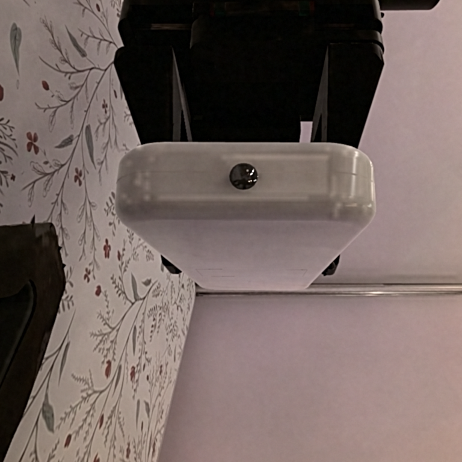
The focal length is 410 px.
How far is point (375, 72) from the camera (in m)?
0.144
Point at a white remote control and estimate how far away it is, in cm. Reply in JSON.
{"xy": [198, 215], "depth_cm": 7.8}
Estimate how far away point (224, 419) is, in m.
0.619
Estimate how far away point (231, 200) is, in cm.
7.7
